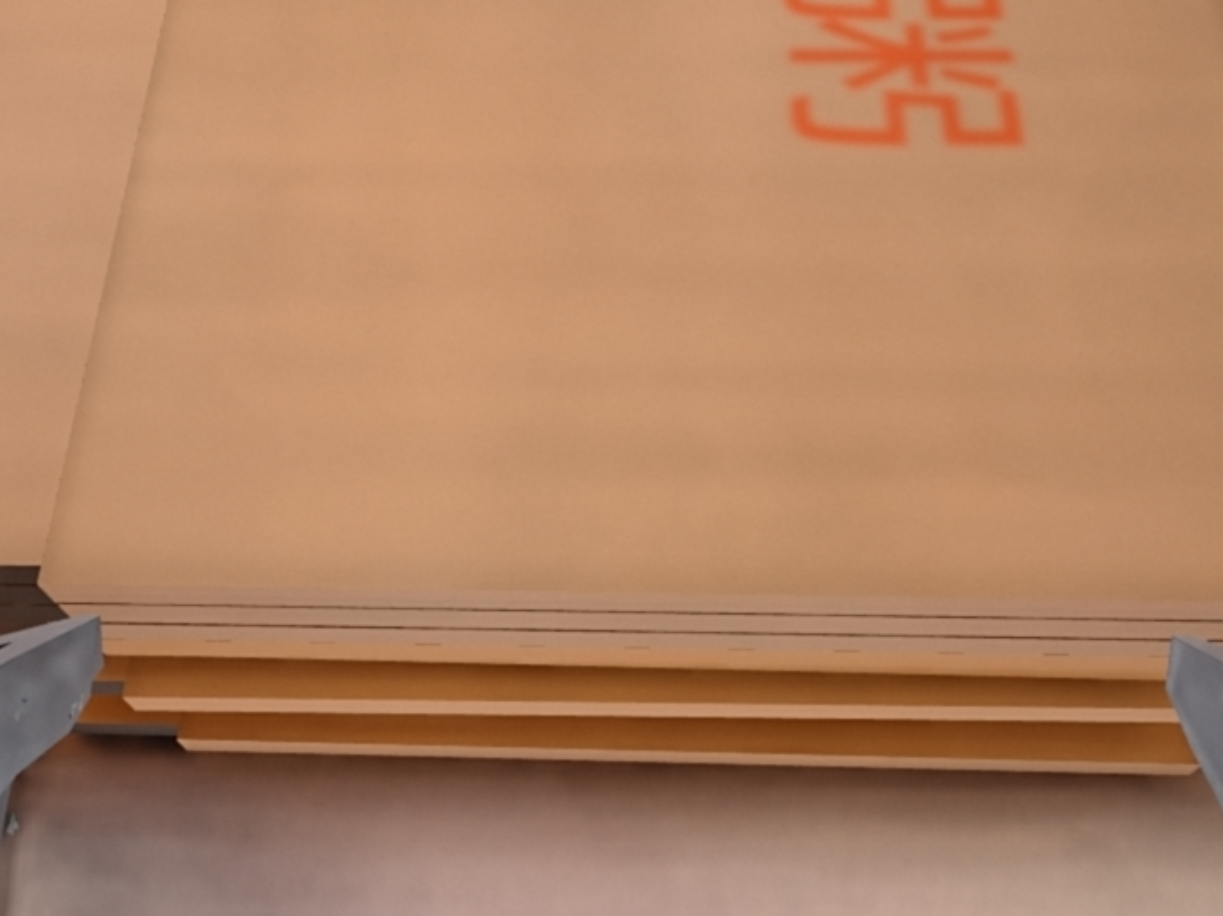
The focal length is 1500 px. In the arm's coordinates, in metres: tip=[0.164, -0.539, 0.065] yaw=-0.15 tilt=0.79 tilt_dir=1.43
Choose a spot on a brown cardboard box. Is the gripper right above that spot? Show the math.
Brown cardboard box: at (976, 630)
Going straight down, the gripper lands at: (627, 886)
Error right in the picture ≈ 0.039 m
Error up in the picture ≈ 0.019 m
Picture right, in the arm's axes = (cos(yaw), sin(yaw)) = (cos(-0.15), sin(-0.15)) = (0.989, -0.149)
Picture up, in the arm's axes = (-sin(yaw), cos(yaw)) = (0.149, 0.989)
Move = error right × picture right + error up × picture up = 0.039 × (0.989, -0.149) + 0.019 × (0.149, 0.989) = (0.041, 0.013) m
Target = tip + move = (0.164, -0.539) + (0.041, 0.013) = (0.205, -0.526) m
Length of the move = √(0.041² + 0.013²) = 0.043 m
Lined up (within 0.02 m)? 0.043 ≥ 0.02, so no
